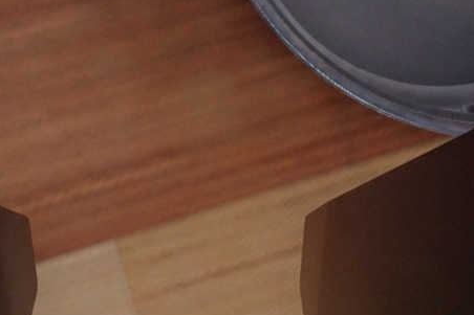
Q1. Would you say point (206,306) is less than 3 cm from the gripper's fingertips? True or false?
A1. false

